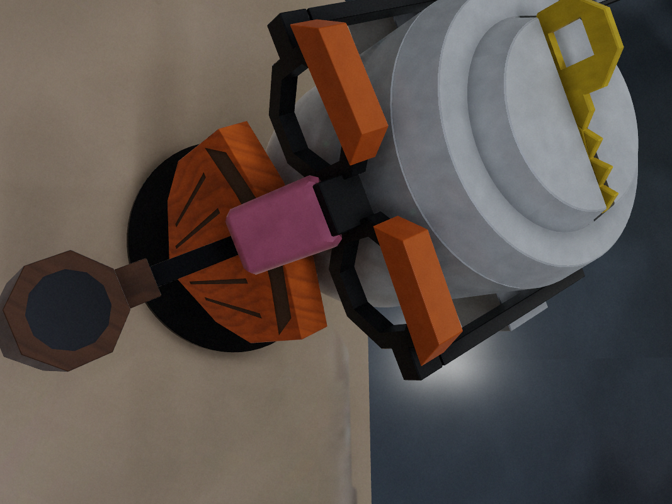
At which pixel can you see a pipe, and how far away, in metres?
(67,321), 0.138 metres

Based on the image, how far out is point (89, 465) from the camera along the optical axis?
0.273m

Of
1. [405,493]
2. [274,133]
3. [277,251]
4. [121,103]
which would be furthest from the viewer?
[405,493]

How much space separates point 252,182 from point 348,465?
0.205 metres

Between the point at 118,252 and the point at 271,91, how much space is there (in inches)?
6.16

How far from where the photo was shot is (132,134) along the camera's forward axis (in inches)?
12.01

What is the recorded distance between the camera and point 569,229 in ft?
0.529

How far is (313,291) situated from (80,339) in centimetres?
7.3

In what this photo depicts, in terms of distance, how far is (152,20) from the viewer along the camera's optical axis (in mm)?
319

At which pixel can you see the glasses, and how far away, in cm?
(331, 221), 15.3 cm

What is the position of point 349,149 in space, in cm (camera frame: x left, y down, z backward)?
(-0.3, -2.2, -14.4)

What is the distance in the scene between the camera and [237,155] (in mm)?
188

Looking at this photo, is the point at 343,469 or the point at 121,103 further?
the point at 343,469

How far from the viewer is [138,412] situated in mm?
287

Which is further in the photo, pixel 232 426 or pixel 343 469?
pixel 343 469

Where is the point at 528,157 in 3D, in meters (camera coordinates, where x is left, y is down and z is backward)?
(-0.042, -0.021, -0.146)

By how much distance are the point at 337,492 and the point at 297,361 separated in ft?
0.228

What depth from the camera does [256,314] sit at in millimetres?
212

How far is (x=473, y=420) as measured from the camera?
5.231ft

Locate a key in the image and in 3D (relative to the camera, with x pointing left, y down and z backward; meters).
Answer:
(575, 75), at (-0.055, -0.041, -0.154)
